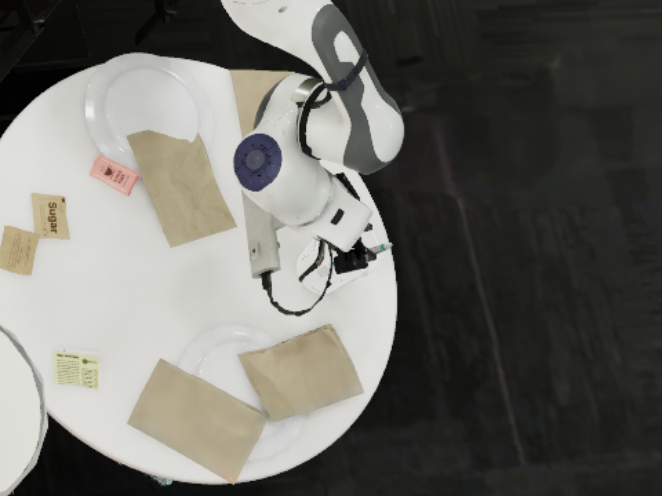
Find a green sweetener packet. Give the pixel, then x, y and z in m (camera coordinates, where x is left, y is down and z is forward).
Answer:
[84, 369], at (0.319, 0.158, 4.320)

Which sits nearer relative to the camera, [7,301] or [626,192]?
[7,301]

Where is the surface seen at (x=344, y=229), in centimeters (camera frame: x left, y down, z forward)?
(-1.7, -2.3, 420.3)

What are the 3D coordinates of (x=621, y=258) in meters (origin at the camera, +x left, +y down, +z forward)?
(-0.488, 0.017, 5.602)

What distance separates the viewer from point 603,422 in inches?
215.57

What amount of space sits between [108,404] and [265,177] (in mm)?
419

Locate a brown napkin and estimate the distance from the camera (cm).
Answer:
[301, 378], 444.1 cm

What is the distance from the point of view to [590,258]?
557.7cm

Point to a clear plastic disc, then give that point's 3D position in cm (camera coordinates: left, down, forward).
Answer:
[213, 365], at (15.5, 15.5, 438.8)

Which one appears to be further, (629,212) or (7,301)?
(629,212)

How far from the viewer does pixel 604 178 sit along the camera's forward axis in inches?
222.25

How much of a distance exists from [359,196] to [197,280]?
288 mm

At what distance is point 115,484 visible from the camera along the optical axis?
508.3 cm

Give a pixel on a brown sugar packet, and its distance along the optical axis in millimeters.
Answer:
(46, 214), 4378 millimeters

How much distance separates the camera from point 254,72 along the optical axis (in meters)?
4.592

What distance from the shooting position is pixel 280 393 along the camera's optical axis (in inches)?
173.63

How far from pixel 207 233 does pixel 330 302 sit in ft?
0.635

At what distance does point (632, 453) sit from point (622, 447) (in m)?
0.020

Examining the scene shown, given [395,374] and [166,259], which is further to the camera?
[395,374]

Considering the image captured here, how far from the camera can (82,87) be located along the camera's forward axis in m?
4.473

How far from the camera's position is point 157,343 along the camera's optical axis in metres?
4.381
